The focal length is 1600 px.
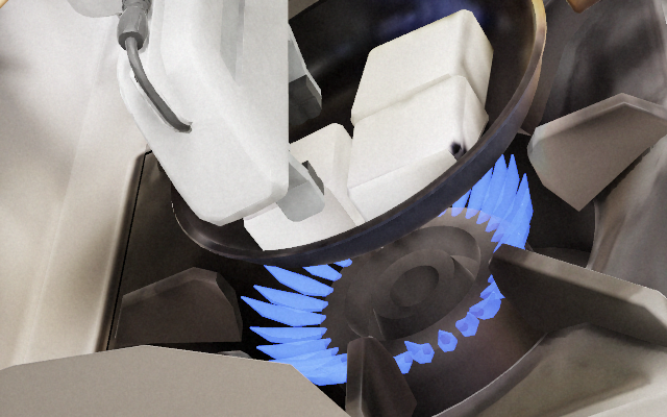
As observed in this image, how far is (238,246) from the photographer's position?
738mm

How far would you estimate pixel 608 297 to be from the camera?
604 millimetres

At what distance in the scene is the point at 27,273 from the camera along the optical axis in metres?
0.847

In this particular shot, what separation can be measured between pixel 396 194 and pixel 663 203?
0.366ft

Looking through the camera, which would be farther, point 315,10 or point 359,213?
point 315,10

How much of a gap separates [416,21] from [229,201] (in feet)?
0.757

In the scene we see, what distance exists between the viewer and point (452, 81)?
0.702 meters

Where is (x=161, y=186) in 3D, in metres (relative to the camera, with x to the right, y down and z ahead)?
(-0.094, -0.012, 0.870)

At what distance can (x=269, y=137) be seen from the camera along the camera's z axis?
61.7 centimetres

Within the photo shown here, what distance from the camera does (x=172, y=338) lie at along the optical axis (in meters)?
0.774

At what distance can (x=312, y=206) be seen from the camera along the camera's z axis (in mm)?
681

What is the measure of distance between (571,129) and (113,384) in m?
0.272

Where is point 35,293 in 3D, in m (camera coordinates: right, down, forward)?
(-0.157, 0.045, 0.845)

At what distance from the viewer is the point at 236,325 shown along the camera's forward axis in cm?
76.7

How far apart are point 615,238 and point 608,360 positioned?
8.4 cm

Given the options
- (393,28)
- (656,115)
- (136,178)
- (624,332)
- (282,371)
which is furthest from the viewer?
(136,178)

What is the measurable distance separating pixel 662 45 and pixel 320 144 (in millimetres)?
163

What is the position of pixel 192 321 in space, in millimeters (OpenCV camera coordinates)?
(-68, 54, 767)

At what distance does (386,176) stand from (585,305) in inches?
4.22

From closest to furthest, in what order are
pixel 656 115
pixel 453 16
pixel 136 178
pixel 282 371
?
pixel 282 371 → pixel 656 115 → pixel 453 16 → pixel 136 178

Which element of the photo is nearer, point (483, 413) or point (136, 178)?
point (483, 413)

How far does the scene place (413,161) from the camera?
0.675 metres

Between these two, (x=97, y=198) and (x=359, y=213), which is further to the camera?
(x=97, y=198)
